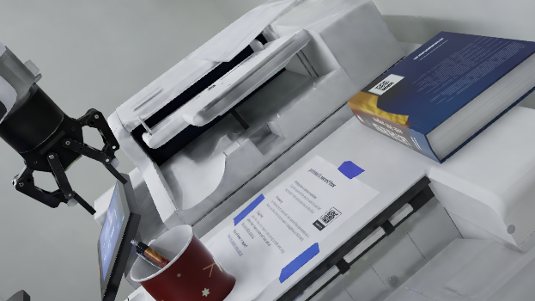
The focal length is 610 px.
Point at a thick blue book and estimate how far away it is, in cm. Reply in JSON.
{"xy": [440, 83], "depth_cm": 78.7}
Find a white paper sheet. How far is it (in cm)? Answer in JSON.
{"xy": [288, 216], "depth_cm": 83.0}
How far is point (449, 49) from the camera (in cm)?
86.2
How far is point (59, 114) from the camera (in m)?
0.748
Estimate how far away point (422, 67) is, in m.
0.863
